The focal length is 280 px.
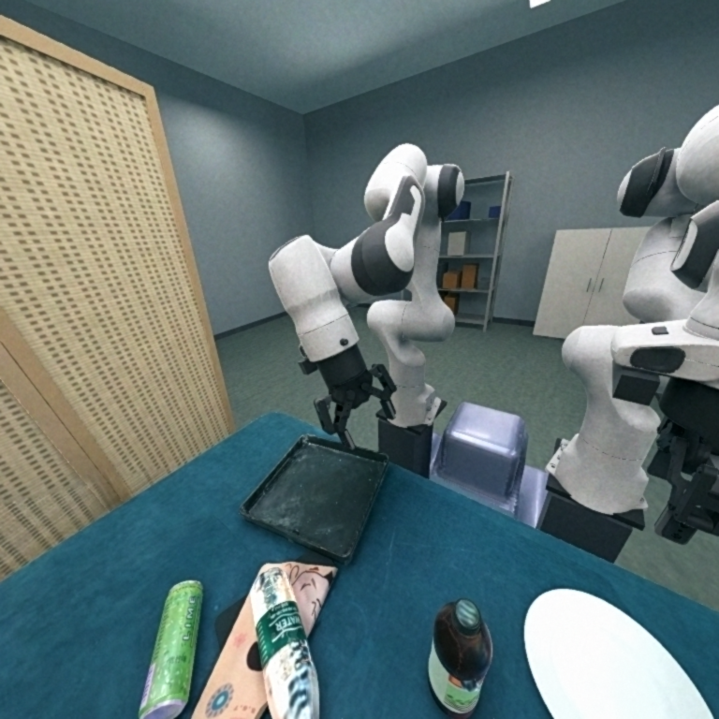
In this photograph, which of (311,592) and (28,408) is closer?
(311,592)

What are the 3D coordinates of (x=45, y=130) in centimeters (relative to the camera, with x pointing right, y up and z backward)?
(-69.3, 50.5, -60.8)

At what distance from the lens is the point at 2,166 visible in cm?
55.3

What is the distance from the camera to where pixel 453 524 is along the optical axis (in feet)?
1.95

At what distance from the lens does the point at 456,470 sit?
85.1 centimetres

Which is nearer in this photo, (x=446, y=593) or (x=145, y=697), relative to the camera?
(x=145, y=697)

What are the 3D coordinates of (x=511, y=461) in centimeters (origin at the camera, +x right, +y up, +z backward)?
(40.9, -27.3, -74.0)

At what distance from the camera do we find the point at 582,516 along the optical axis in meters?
0.62

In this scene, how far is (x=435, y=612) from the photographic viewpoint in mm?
461

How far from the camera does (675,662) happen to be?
38.5cm

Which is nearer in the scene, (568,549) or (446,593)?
(446,593)

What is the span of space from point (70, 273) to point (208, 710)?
0.89m

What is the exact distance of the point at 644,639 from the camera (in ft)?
1.35

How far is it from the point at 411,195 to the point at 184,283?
87.0 cm

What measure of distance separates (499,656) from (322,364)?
51.0 cm

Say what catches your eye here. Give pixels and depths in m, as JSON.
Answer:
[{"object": "green drink can", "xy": [180, 629], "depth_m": 0.416}, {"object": "black tray", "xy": [326, 522], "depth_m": 0.610}, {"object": "dark brown drink bottle", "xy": [454, 650], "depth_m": 0.308}, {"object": "water bottle", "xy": [277, 637], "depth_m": 0.391}]

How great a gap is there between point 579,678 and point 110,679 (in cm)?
68.1

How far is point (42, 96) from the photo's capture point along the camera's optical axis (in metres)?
0.60
